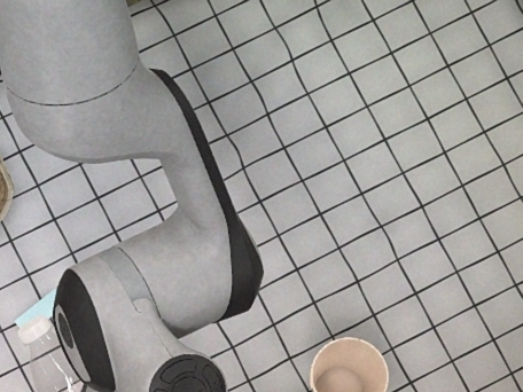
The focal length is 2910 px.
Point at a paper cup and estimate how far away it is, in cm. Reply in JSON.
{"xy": [344, 373], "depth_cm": 282.0}
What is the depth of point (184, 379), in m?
2.39
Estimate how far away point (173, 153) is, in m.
2.36
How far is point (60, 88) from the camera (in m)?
2.25
